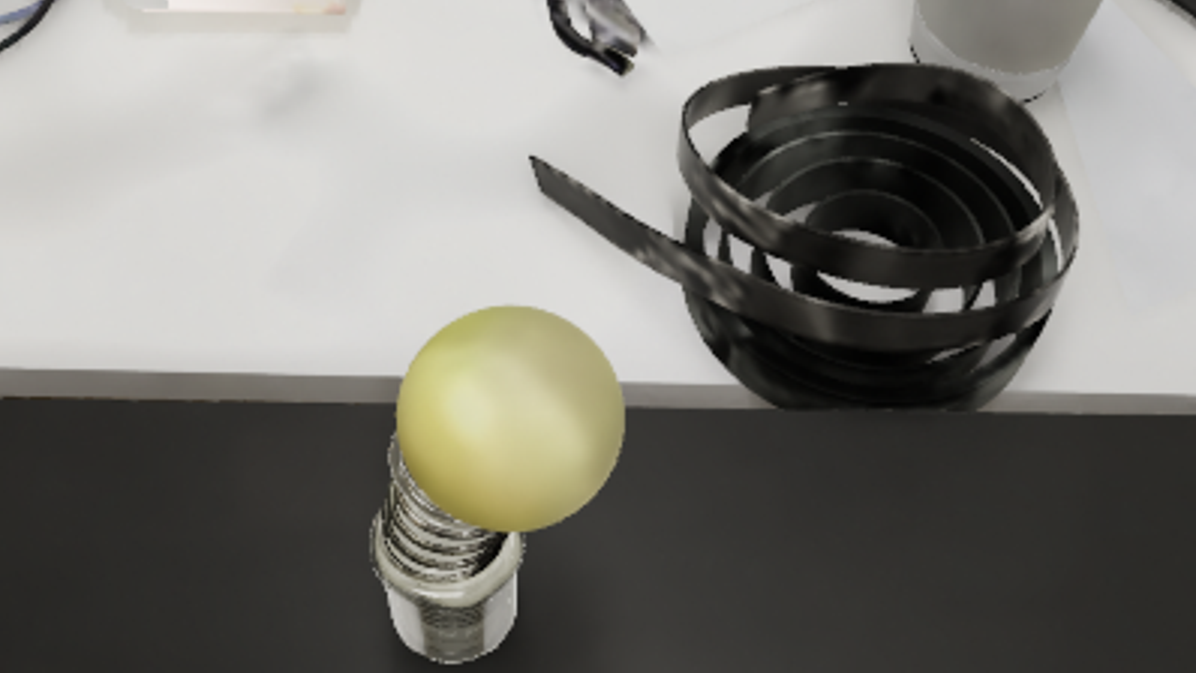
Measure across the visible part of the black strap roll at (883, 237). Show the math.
True span ≈ 25.4 cm
Opposite edges: (601, 237), (1078, 237)
Span in the image = 1078 − 601 = 477 px
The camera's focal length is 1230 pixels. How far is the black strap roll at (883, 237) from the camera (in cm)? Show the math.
Depth = focal length × true span / span in the image = 1230 × 25.4 / 477 = 65.5 cm
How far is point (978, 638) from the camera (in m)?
0.55
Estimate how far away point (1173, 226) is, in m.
0.72
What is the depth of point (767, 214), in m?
0.56
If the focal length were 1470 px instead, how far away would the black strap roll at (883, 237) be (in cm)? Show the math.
Depth = focal length × true span / span in the image = 1470 × 25.4 / 477 = 78.3 cm
